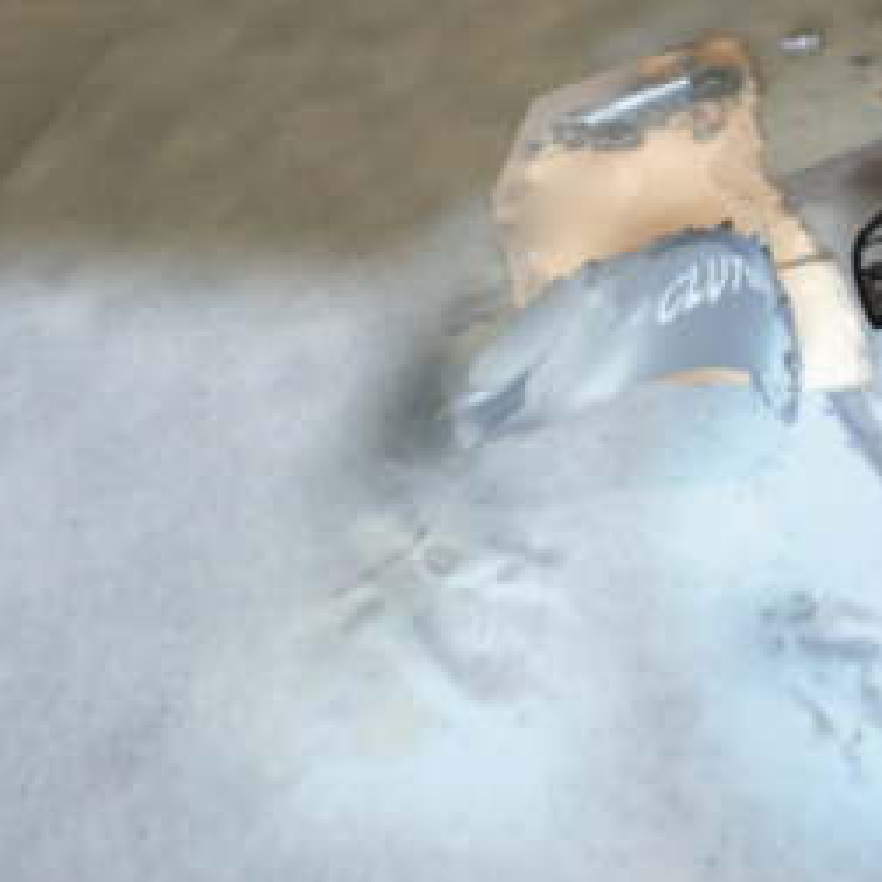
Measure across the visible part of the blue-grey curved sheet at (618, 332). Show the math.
Real size ≈ 32.9 cm
Endpoints: (476, 353), (790, 307)
Size in pixels = sqrt((790 - 476)^2 + (353 - 307)^2) = 317 px
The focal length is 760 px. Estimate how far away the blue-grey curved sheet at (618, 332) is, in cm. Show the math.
Depth = focal length * real size / size in pixels = 760 * 32.9 / 317 = 78.9 cm
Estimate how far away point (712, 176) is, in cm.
95.0
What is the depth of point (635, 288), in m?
0.76
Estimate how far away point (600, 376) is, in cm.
72.6
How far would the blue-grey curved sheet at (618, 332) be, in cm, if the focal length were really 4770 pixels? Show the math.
Depth = focal length * real size / size in pixels = 4770 * 32.9 / 317 = 495.1 cm
